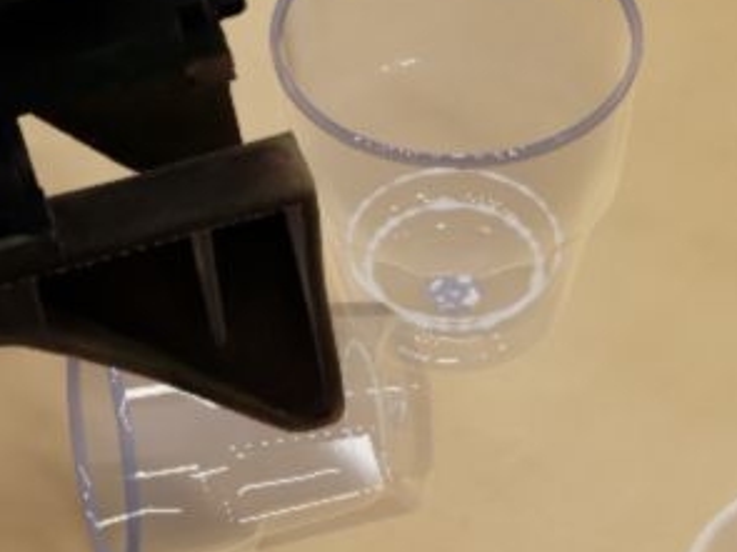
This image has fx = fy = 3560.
the wide clear tumbler @ (408, 143) distance to camera:
0.870 m
straight-line distance point (71, 278) to the wide clear tumbler @ (408, 143):
0.172 m
lens-to-point (448, 428) distance:
0.841 m
point (243, 398) distance from lens:
0.745 m
point (113, 218) range from camera:
0.696 m
